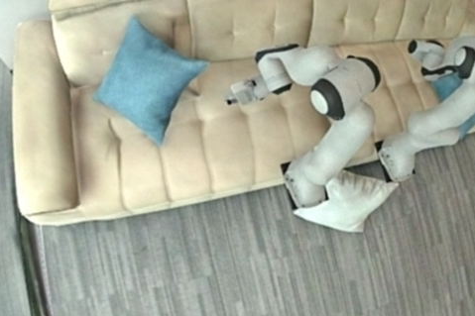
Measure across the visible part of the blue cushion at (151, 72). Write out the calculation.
Actual size ≈ 34.1 cm
Opposite edges: (125, 117), (167, 45)
Apparent size = √((167 − 125)² + (117 − 45)²) = 83 px
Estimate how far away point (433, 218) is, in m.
1.934
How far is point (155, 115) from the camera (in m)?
1.348
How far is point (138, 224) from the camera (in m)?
1.764
